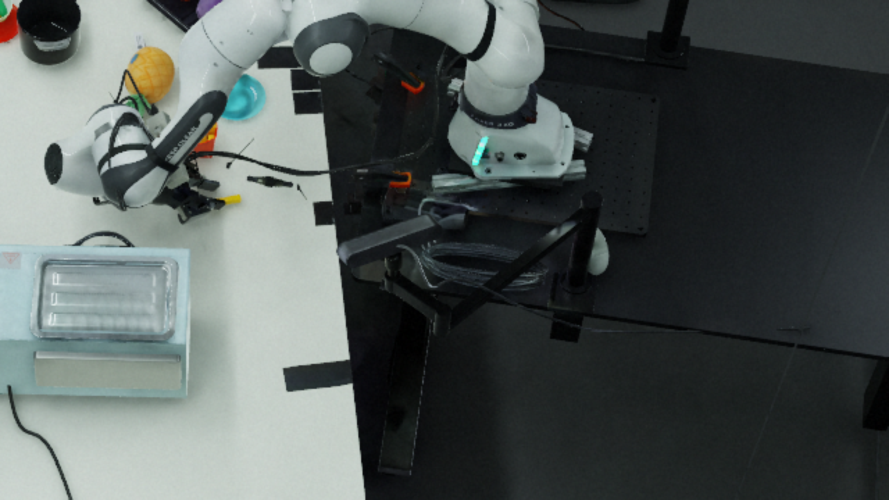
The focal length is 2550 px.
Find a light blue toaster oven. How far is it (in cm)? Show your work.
Position in the image: (140, 375)
Opposite edges: (95, 232), (95, 395)
Size in the image = 395 - 232 = 163 px
Physical size: about 26.6 cm
Distance = focal length * physical size / size in the image = 2550 * 26.6 / 163 = 416.1 cm
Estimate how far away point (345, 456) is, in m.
4.17
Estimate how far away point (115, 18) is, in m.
4.62
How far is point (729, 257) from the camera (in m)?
4.44
